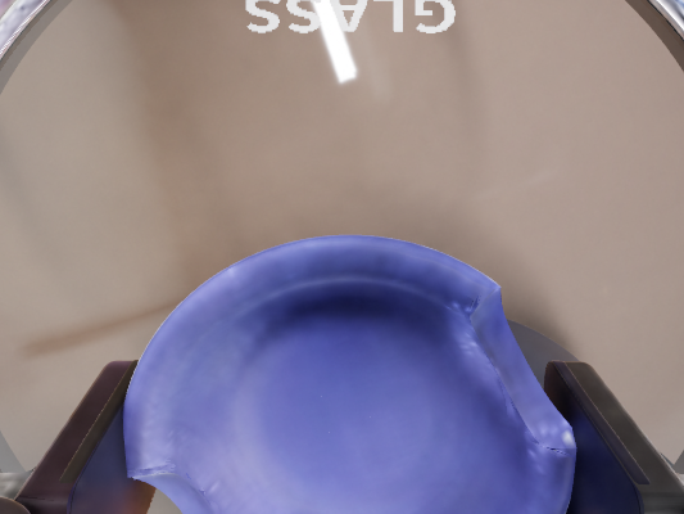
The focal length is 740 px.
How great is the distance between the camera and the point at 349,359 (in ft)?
0.35

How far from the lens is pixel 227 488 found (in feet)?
0.36

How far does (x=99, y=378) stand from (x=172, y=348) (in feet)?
0.06

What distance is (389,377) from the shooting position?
0.11 metres

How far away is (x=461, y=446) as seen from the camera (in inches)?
4.35

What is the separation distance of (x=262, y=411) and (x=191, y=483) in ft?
0.05

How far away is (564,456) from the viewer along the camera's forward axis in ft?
0.32

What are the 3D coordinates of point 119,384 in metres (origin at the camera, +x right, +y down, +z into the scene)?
(-0.031, 0.018, 0.101)

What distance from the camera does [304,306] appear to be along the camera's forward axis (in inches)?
4.05

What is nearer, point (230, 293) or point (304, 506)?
point (230, 293)

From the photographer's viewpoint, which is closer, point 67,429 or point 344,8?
point 67,429

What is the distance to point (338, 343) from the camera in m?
0.11

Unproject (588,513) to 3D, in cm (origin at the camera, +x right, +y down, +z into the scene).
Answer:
(3.1, 3.2, 9.3)

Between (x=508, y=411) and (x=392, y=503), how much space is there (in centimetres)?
2.5

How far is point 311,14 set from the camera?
118 millimetres

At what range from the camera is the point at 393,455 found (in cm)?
11.2

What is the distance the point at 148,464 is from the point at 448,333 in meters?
0.04

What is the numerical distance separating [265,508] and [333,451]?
1.4 cm

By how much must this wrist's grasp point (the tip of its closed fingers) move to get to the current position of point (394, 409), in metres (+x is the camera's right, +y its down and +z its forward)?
(0.007, -0.001, -0.010)

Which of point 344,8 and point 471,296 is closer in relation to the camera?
point 471,296

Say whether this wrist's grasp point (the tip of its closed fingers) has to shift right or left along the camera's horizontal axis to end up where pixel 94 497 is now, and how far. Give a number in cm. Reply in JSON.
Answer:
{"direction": "left", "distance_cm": 2.9}

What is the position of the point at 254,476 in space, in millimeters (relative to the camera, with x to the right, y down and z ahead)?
(-13, 33, 112)

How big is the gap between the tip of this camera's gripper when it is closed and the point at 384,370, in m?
0.01
